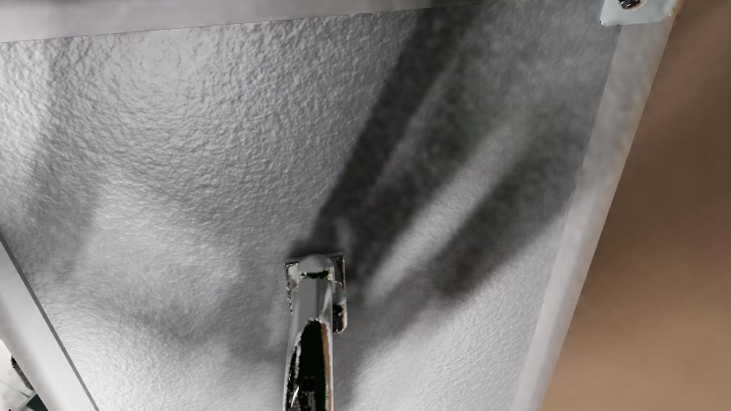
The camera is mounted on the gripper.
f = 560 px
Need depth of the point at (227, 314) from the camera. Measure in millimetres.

around 136 millimetres

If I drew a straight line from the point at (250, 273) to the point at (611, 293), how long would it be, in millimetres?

around 289 millimetres

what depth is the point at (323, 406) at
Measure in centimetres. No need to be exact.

around 11 centimetres

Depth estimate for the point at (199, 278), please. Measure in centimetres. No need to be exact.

around 13 centimetres

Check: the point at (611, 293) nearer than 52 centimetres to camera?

yep

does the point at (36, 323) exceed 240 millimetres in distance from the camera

nope

